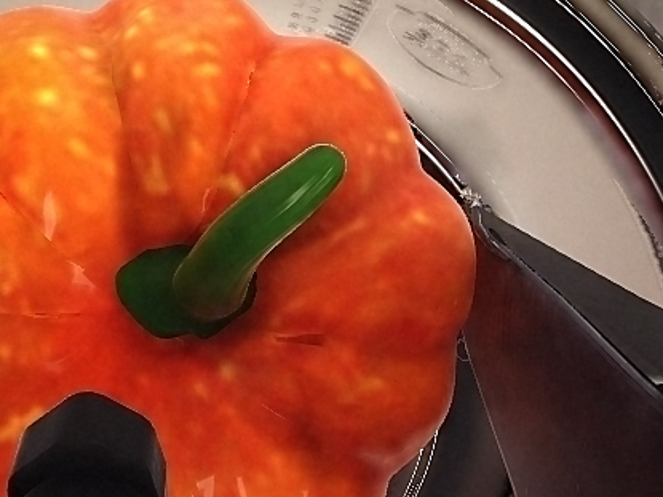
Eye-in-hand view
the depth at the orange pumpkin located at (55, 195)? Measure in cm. 10.1 centimetres
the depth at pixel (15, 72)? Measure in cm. 10.2 centimetres
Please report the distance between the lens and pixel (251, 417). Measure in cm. 10.7 centimetres
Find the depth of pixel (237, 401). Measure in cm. 10.7 centimetres
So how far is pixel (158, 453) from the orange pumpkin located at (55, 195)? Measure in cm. 5.0 centimetres
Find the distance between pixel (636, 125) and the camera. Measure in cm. 20.3 centimetres
